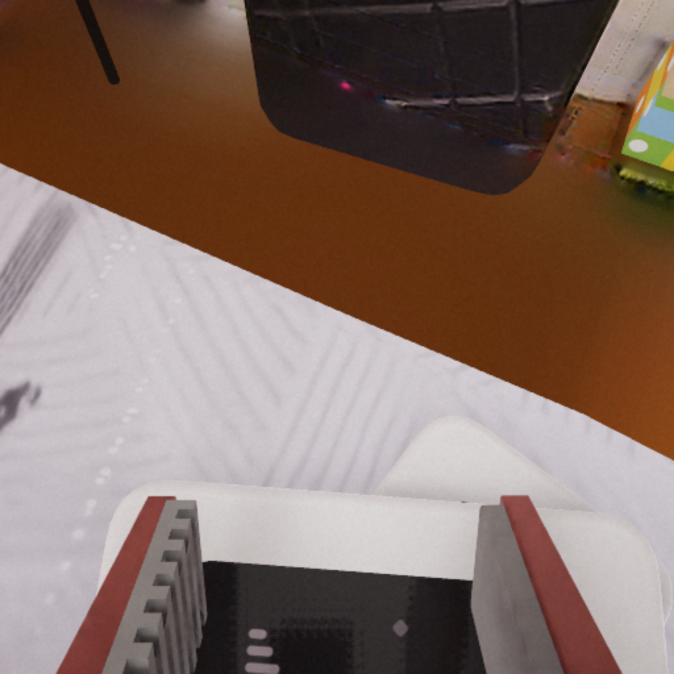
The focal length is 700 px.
Query: Please tell me the depth of the spot at pixel (337, 42) as seen from the camera.
Result: 683 mm
Query: hey which is further back, the spot at pixel (627, 144) or the spot at pixel (618, 535)
Result: the spot at pixel (627, 144)
Query: What is the distance between the camera and the spot at pixel (549, 109)?
Result: 699 mm
